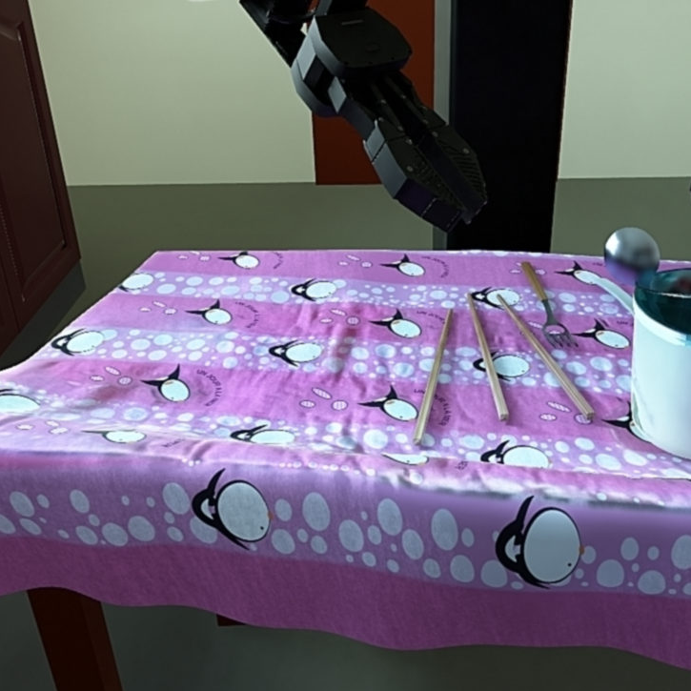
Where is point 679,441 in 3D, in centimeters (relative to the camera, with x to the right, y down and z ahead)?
(24.8, 7.1, 61.1)

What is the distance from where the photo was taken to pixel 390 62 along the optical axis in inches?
25.39

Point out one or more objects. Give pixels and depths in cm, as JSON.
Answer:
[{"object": "steel spoon", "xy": [634, 262], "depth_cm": 61.0}, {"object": "wooden chopstick", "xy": [541, 352], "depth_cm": 76.0}]

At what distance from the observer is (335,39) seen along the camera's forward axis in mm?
630

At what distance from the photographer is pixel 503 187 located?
112.5 cm

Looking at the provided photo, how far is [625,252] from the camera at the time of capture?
612 mm

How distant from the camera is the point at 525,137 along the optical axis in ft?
3.588

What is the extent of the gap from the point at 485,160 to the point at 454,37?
162 millimetres

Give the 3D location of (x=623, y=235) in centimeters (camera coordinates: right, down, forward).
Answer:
(20.8, -8.2, 61.5)

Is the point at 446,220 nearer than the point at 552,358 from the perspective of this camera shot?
Yes

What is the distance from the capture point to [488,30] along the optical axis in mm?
1028

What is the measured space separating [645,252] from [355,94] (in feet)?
0.821

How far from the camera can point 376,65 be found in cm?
63.7

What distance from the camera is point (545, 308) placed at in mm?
838

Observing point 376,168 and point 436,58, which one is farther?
point 436,58

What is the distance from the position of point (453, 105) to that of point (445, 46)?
0.265ft

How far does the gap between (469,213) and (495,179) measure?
0.505 meters

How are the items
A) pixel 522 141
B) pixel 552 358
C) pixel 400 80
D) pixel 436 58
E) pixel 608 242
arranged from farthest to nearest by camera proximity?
pixel 436 58 → pixel 522 141 → pixel 552 358 → pixel 400 80 → pixel 608 242
